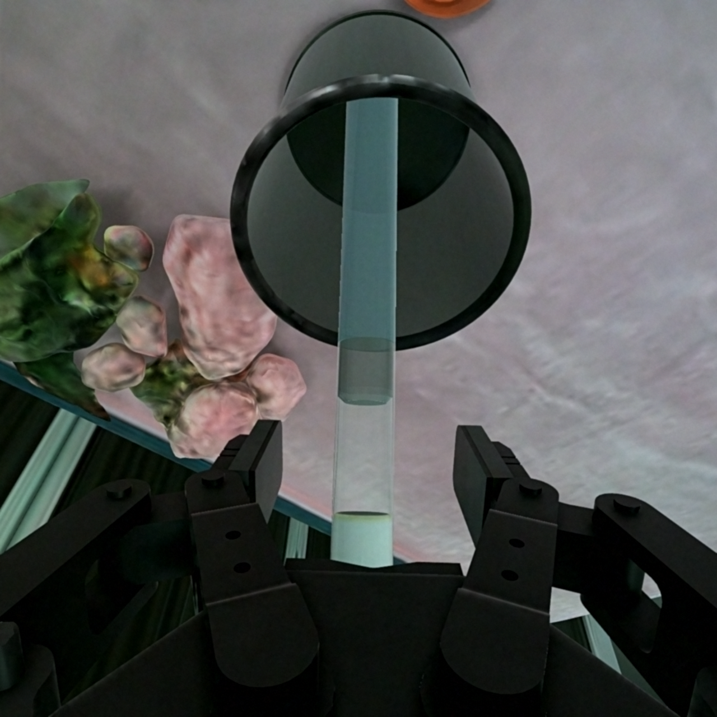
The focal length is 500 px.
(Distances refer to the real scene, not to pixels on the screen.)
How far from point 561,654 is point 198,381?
24.9cm

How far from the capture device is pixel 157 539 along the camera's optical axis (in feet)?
0.347

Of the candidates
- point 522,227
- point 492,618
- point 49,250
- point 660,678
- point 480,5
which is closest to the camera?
point 492,618

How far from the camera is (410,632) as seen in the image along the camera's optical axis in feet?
0.238

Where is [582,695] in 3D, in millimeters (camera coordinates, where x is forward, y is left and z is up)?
(63, -28, -42)

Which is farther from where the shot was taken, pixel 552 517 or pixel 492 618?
pixel 552 517

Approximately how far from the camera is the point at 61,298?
23.0 cm

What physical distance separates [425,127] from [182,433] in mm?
213

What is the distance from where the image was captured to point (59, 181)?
0.209m

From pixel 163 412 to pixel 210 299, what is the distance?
0.378 ft

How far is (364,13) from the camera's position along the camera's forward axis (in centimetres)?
19.2

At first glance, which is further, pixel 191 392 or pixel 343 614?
pixel 191 392

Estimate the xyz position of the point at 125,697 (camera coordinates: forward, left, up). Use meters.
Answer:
(0.061, 0.028, -0.041)

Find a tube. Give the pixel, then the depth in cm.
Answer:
[361, 299], 16.4 cm

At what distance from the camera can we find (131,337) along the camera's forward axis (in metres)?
0.234

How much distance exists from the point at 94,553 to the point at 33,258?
176mm

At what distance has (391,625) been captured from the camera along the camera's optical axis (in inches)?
2.90

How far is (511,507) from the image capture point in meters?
0.105
